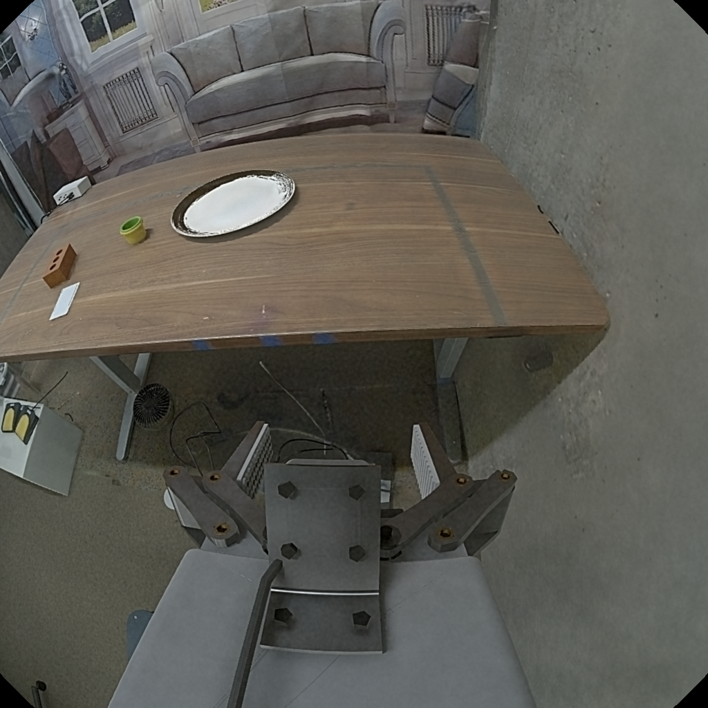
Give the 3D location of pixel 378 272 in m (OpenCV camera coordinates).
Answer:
(0.036, -0.119, 0.465)

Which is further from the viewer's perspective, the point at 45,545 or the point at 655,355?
the point at 45,545

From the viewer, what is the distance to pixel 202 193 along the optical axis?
61.7 cm

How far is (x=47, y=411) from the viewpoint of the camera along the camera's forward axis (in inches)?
38.30

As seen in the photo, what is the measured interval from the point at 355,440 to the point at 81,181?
1.397 metres

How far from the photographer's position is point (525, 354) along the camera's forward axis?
2.416 ft

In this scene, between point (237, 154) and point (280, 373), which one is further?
point (280, 373)

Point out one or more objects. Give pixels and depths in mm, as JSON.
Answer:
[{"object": "floor fan", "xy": [156, 406], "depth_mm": 1208}, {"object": "orange brick", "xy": [59, 266], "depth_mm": 474}]

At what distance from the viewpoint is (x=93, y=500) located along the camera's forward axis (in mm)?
1024

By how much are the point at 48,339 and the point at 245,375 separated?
97.1 centimetres

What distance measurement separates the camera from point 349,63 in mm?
645

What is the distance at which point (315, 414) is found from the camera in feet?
4.177

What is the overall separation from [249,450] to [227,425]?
1.212 m

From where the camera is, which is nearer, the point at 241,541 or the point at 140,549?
the point at 241,541

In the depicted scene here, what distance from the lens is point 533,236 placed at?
52.5 cm

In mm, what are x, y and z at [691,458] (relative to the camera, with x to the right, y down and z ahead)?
(429, 132, 244)

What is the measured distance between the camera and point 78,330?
16.65 inches

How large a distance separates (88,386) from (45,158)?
1.153m
